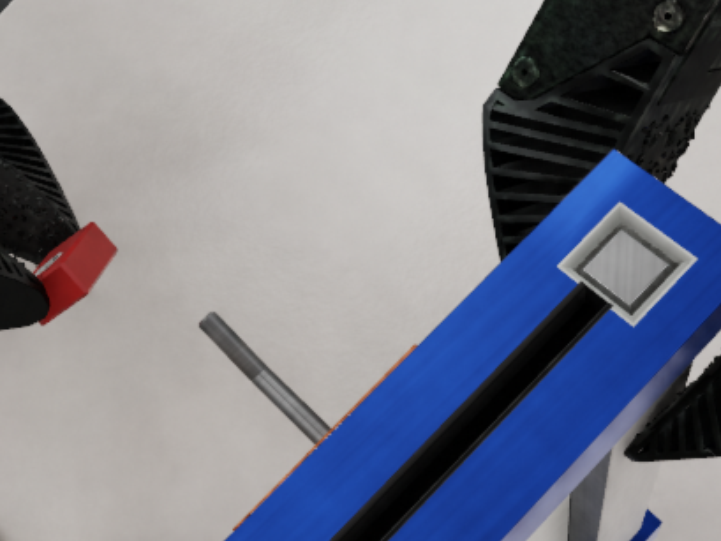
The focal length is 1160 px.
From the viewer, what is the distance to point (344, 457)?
0.156 metres

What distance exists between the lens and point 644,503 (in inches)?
10.97

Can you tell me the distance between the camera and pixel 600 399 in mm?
155

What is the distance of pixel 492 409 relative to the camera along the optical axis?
0.533ft

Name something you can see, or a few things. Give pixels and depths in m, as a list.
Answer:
- red block (60,275): 0.261 m

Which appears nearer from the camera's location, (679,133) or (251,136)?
(679,133)

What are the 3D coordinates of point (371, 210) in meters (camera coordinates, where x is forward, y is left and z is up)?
(0.432, -0.004, 0.022)

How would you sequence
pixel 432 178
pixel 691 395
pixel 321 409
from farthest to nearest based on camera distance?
pixel 432 178
pixel 321 409
pixel 691 395

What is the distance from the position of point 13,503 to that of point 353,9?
23.2 centimetres

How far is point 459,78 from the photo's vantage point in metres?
0.450

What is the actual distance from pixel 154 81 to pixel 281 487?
34.0 centimetres

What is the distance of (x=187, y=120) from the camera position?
1.511ft

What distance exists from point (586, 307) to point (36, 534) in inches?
11.33

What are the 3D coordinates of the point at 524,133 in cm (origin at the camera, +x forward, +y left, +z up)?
(19.4, -2.7, 2.3)

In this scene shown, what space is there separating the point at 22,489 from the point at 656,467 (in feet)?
0.796

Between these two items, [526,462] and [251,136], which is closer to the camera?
[526,462]

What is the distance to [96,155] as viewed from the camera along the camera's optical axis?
46.0 centimetres

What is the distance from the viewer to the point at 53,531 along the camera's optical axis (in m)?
0.400
